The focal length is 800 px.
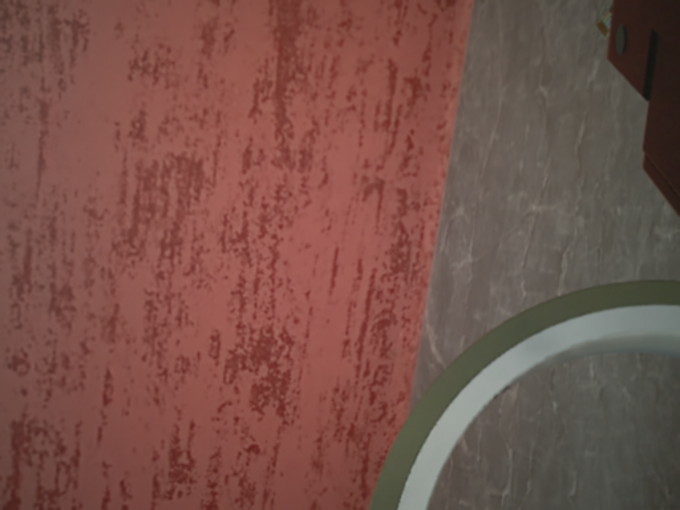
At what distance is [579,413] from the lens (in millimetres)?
412

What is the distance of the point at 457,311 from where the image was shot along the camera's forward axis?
0.548 m

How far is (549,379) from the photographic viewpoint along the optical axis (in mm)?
439

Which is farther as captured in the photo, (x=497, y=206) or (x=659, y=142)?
(x=497, y=206)

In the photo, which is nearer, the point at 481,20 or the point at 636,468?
the point at 636,468

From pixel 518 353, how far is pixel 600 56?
33.6 cm

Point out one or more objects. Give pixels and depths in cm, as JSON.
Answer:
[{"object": "tape roll", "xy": [517, 351], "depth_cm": 11.8}]

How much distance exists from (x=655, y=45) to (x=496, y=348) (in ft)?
0.173

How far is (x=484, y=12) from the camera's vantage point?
1.765 ft

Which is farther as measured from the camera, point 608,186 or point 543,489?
point 543,489

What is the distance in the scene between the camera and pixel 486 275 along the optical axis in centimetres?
51.2

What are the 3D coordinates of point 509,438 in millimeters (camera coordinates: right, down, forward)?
(100, 109, 474)

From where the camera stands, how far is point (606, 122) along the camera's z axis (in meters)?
0.406

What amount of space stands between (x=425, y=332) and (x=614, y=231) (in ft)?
0.731

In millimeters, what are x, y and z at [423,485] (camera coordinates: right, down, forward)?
(12, 32, 112)

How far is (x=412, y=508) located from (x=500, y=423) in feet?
1.279

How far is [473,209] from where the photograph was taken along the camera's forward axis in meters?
0.535

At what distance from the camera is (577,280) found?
42.1cm
